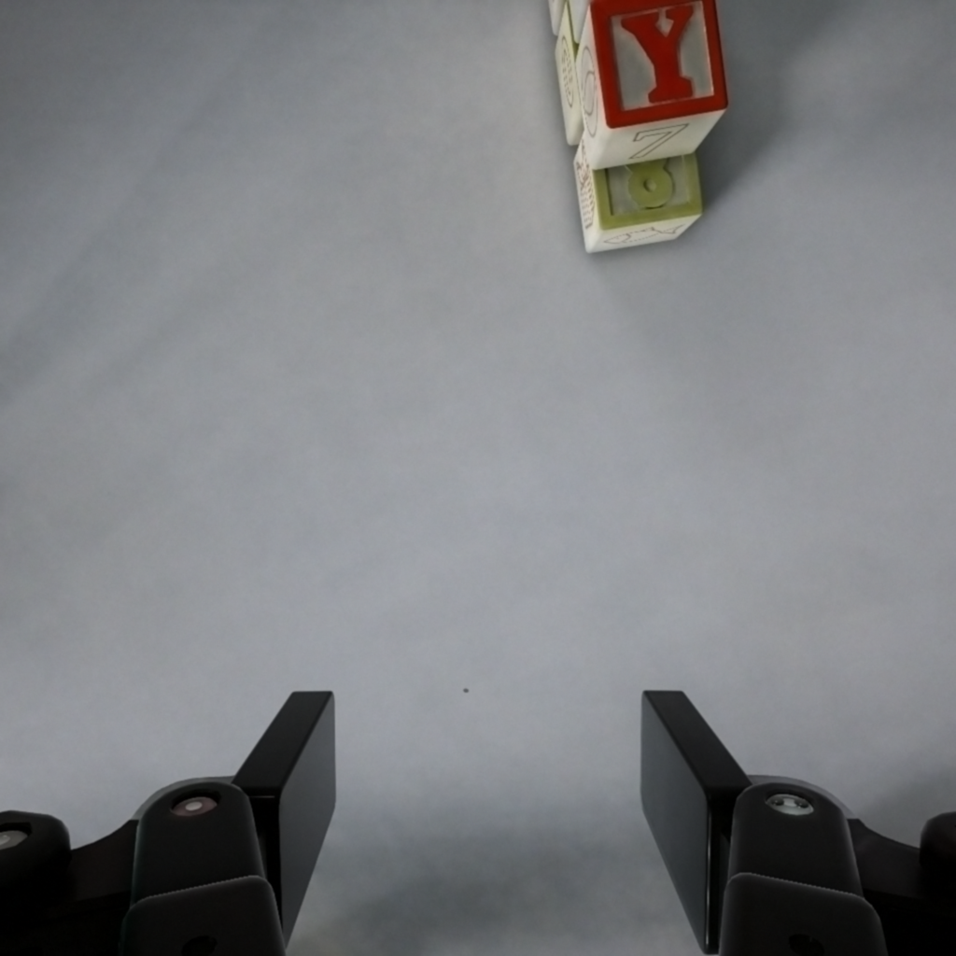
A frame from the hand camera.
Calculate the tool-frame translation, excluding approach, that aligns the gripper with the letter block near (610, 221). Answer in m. 0.036 m to the right, 0.113 m up
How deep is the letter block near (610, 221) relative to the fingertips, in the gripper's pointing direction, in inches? 3.3 in
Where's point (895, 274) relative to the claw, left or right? right
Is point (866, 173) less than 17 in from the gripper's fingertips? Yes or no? yes
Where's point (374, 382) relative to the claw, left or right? left
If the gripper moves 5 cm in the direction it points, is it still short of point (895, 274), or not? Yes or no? yes
